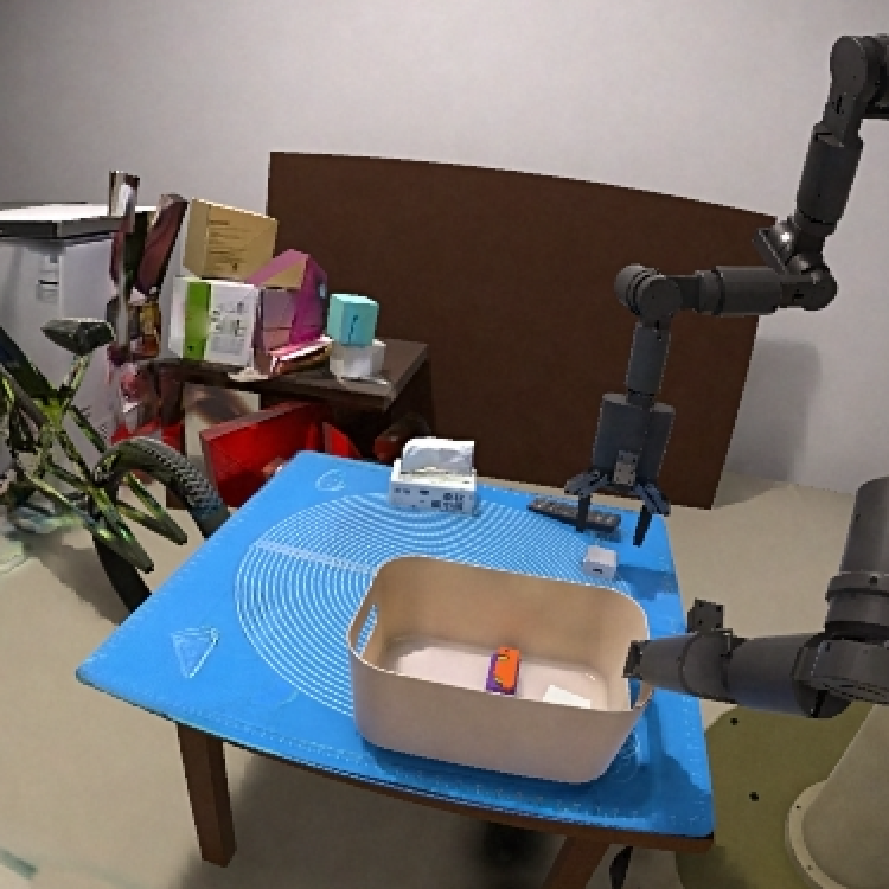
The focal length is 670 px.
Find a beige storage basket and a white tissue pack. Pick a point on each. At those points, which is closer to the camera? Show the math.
Beige storage basket: pixel (423, 615), depth ≈ 73.5 cm
White tissue pack: pixel (413, 489), depth ≈ 104.2 cm
Comparison: 73.5 < 104.2
Answer: beige storage basket
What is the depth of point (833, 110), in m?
0.65
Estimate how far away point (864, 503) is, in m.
0.26
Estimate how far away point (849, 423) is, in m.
2.17
